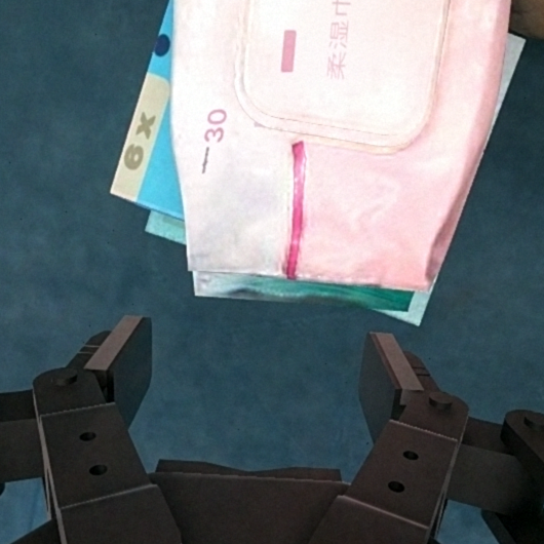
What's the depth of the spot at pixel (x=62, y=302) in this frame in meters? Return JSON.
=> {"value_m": 0.390}
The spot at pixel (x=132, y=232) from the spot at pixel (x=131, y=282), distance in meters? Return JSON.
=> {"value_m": 0.036}
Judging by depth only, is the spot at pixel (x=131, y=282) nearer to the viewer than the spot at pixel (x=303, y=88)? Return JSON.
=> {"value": false}
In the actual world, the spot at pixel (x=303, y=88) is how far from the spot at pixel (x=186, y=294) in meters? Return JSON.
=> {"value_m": 0.252}
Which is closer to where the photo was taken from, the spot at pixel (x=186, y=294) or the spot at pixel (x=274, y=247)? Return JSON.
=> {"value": "spot at pixel (x=274, y=247)"}
